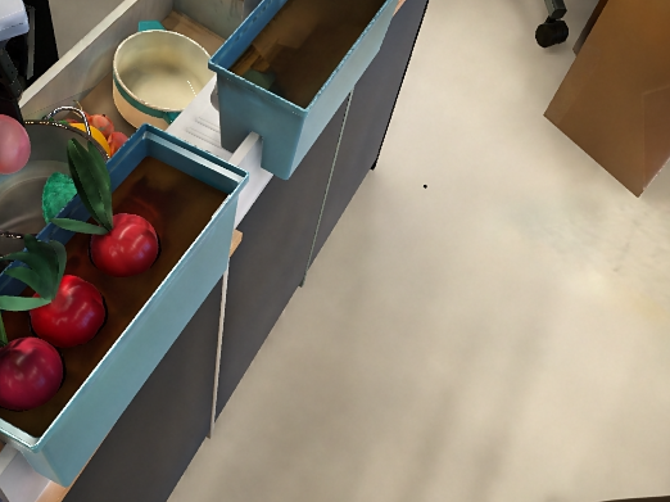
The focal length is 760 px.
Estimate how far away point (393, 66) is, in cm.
123.8
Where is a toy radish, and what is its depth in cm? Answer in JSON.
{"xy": [9, 383], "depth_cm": 48.0}
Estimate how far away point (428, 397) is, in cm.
134.9
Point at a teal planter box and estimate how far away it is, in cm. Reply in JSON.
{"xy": [272, 84], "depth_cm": 68.7}
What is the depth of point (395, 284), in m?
1.46
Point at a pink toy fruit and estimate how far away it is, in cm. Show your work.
Position in the image: (3, 140)
Edges: (5, 115), (14, 171)
Apparent size = √((14 − 5)² + (171 − 115)²) = 57 px
Real size ≈ 4.5 cm
Depth = focal length × real size ÷ apparent size = 760 × 4.5 ÷ 57 = 60.0 cm
